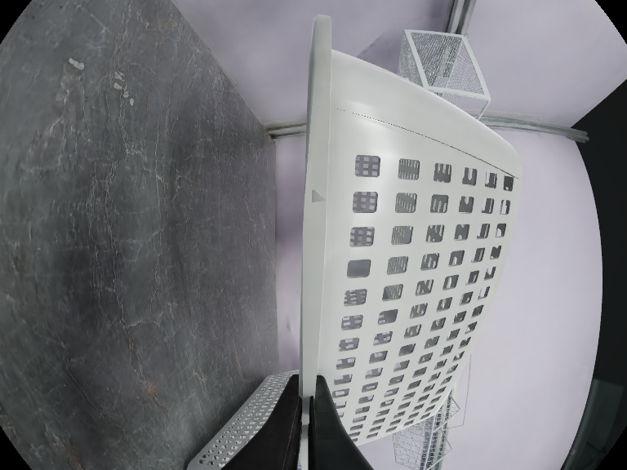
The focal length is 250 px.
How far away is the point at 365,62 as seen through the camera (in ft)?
0.237

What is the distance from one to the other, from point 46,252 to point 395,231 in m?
0.337

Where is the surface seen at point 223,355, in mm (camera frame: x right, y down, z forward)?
(-120, 161, 297)

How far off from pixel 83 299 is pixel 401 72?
0.520 meters

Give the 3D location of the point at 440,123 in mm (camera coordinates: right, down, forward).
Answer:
(42, -37, 71)

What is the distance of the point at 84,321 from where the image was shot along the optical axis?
4.63 inches

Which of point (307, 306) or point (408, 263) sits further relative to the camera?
point (408, 263)

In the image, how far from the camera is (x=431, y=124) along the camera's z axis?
0.230 feet

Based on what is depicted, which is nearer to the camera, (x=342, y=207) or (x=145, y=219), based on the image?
(x=342, y=207)

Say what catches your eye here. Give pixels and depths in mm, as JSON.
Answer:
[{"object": "white mesh hanging basket", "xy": [416, 59], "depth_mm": 267}, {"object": "white plastic basket", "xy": [388, 129], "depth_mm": 66}]

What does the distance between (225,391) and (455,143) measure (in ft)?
1.195

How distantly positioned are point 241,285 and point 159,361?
0.196m

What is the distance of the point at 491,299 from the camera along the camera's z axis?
0.103 meters

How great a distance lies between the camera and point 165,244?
8.57 inches

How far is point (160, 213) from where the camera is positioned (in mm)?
212

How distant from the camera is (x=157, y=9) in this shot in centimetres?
16.0

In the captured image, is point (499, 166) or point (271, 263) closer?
point (499, 166)

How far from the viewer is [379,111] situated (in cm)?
6.5
